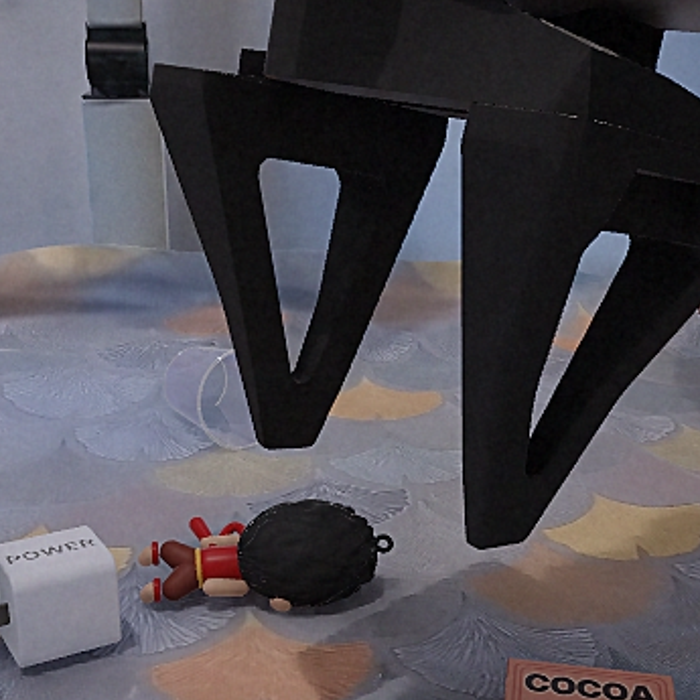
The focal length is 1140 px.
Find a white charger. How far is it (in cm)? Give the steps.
Position in the image: (27, 587)
Edges: (20, 539), (47, 661)
Span in the image = √((47 - 20)² + (661 - 539)²) = 125 px
Real span ≈ 3.3 cm
Depth = focal length · real span / span in the image = 1140 · 3.3 / 125 = 30.1 cm
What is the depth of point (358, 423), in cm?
47.4
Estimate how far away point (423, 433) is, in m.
0.464
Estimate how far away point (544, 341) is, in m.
0.182
